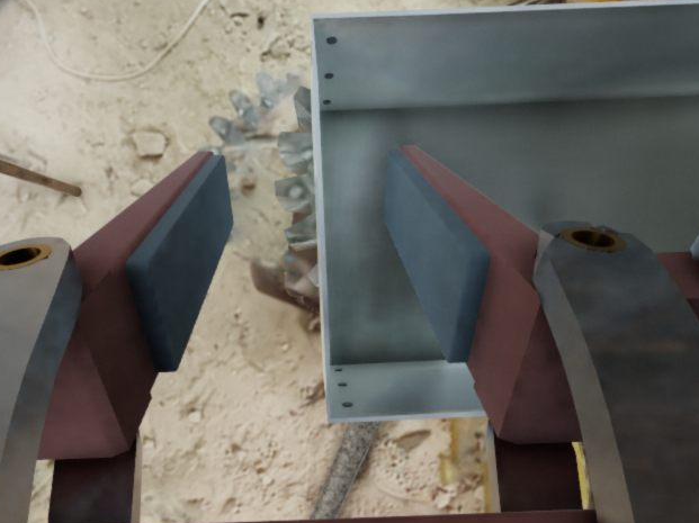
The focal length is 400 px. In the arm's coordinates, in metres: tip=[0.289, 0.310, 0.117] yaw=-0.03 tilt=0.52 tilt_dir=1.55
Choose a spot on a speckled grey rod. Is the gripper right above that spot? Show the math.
Speckled grey rod: pixel (349, 461)
Where the gripper would land: (311, 239)
Gap right in the image ≈ 0.023 m
Gap up in the image ≈ -0.161 m
Image right, in the arm's axes = (cos(yaw), sin(yaw)) = (cos(-0.03), sin(-0.03)) = (1.000, -0.030)
Image up, in the arm's axes = (-sin(yaw), cos(yaw)) = (0.030, 1.000)
Move = gap right * image right + gap up * image up = 0.023 * (1.000, -0.030) + (-0.161) * (0.030, 1.000) = (0.018, -0.162) m
Target = tip + move = (0.289, 0.310) + (0.018, -0.162) = (0.307, 0.148) m
Length of the move = sqrt(0.018^2 + (-0.162)^2) = 0.163 m
Lined up (within 0.02 m)? 0.163 >= 0.02, so no
